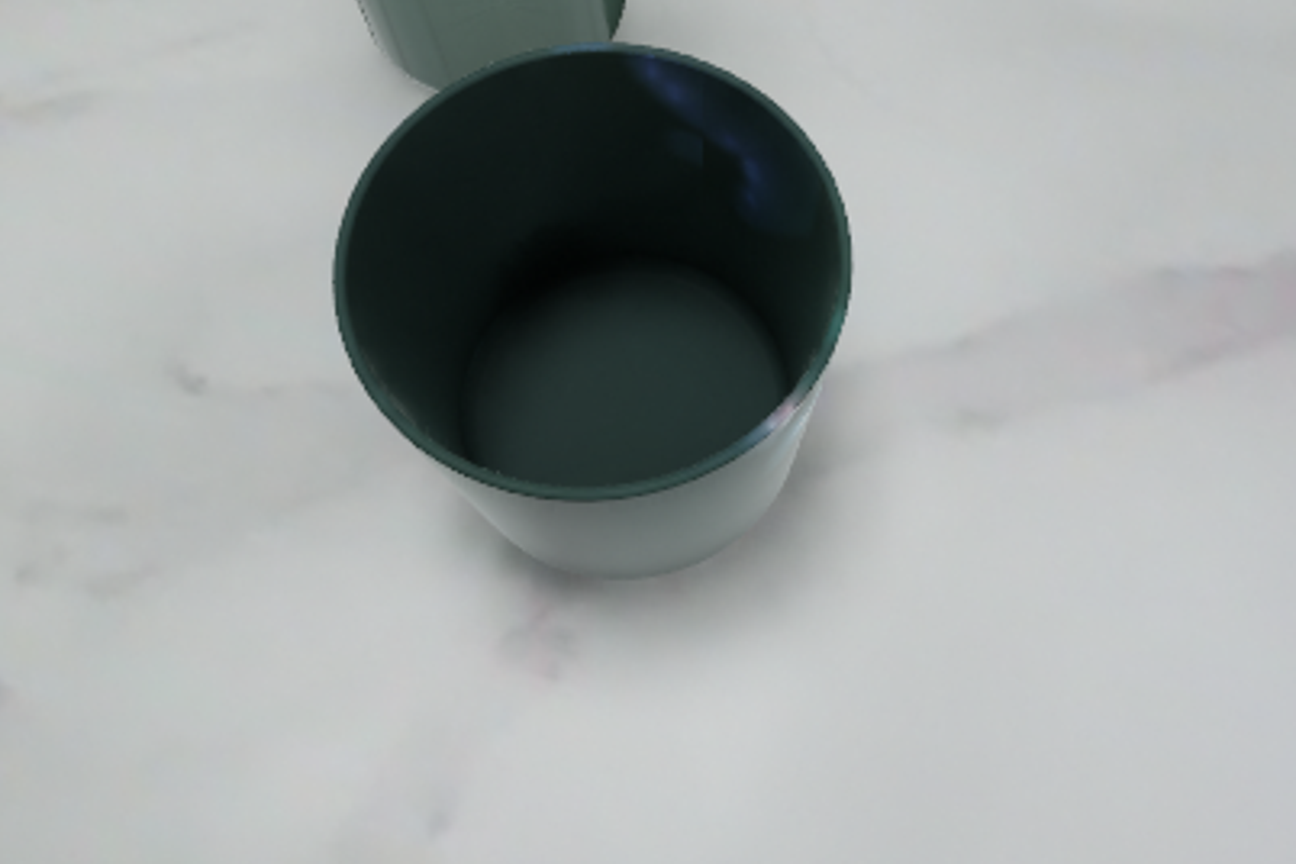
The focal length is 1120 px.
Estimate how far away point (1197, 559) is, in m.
0.270
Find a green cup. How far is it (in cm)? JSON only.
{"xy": [675, 211], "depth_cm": 26.8}
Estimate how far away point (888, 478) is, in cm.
27.6
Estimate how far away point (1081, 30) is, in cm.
32.7
